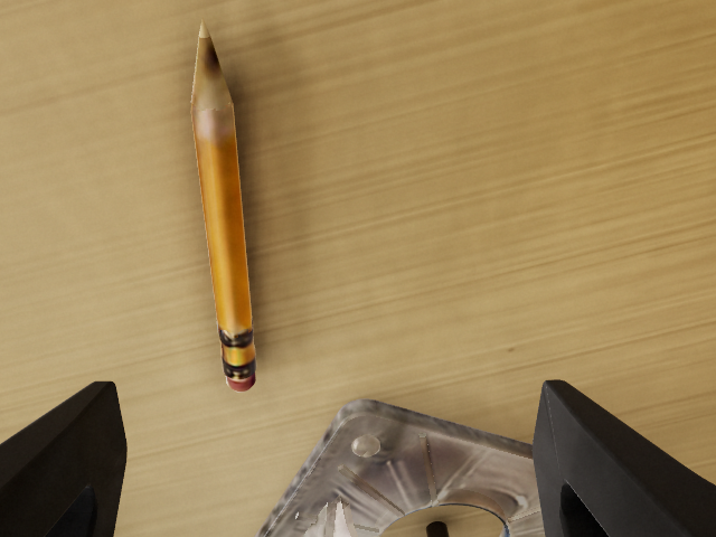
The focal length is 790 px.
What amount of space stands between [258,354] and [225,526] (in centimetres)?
6.5

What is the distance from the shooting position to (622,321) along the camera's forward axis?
180 millimetres

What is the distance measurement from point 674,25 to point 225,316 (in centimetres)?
9.9

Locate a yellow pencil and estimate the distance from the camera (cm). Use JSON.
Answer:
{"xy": [219, 161], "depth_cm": 13.5}

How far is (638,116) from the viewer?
14.7cm

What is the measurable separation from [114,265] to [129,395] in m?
0.04

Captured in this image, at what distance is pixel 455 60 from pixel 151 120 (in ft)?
0.18

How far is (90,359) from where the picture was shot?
172mm

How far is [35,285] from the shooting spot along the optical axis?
15.8cm

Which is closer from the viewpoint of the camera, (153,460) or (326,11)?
(326,11)

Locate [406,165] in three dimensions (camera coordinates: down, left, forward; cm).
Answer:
(-2.0, -0.9, 14.9)

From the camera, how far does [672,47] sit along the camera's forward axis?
0.14 meters

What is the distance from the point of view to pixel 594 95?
14.4 centimetres

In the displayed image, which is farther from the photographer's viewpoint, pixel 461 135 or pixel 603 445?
pixel 461 135

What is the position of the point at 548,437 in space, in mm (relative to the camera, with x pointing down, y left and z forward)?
(24, -26, 109)

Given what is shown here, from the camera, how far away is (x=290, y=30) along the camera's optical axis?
131 millimetres

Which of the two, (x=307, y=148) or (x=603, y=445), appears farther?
(x=307, y=148)

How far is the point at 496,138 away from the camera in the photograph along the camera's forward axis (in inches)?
5.80
